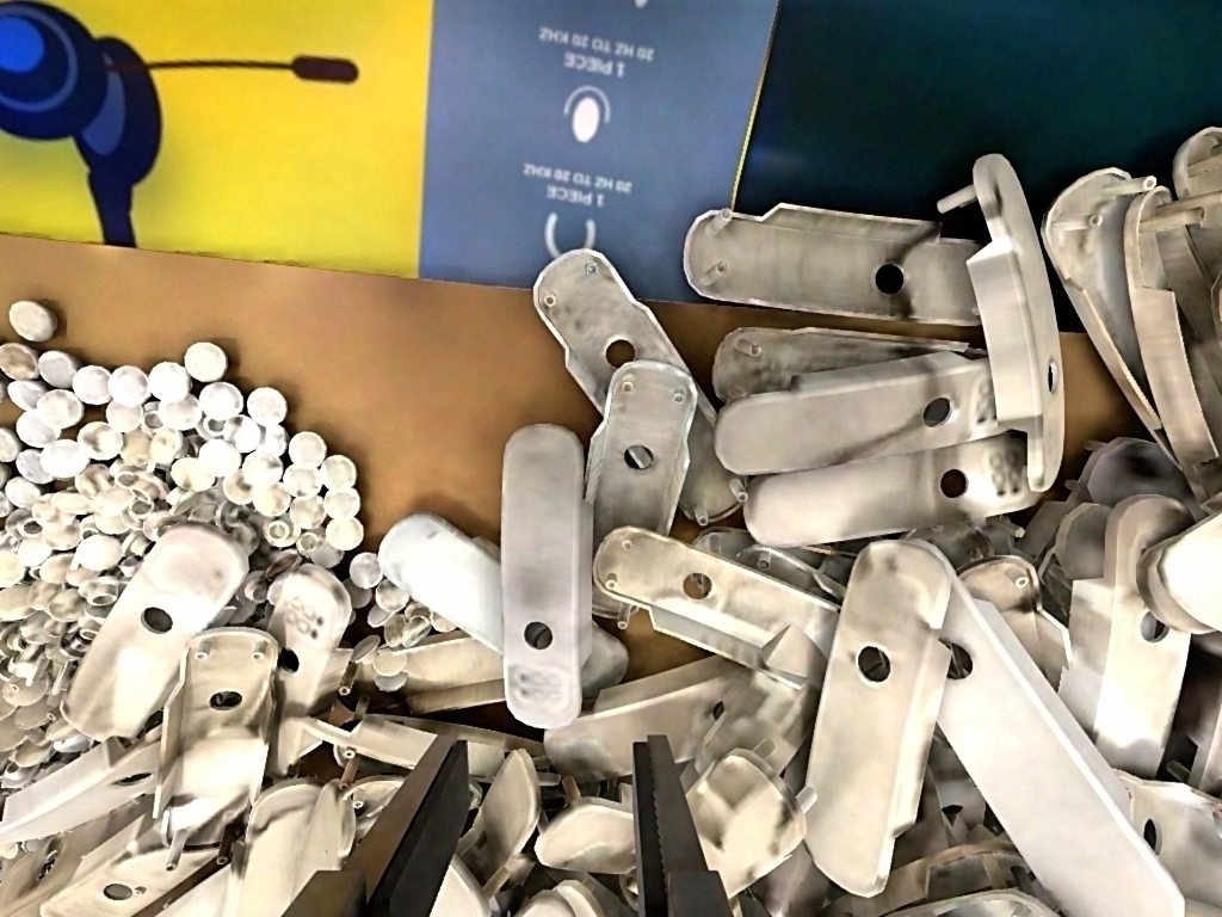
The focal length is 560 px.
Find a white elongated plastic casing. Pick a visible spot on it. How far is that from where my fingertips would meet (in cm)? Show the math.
Where the fingertips would meet: at (551, 773), depth ≈ 11.6 cm
White elongated plastic casing: at (544, 531), depth ≈ 16.1 cm
Ahead = object depth − fingertip depth = 16.1 − 11.6 = 4.5 cm
Right of the fingertips ≈ -0.7 cm
Down from the fingertips ≈ -4.4 cm
Straight-line distance = √(ahead² + right² + down²) = √(4.5² + (-0.7)² + (-4.4)²) = 6.3 cm
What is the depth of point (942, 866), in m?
0.149
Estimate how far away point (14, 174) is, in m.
0.153
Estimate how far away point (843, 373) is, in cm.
15.6
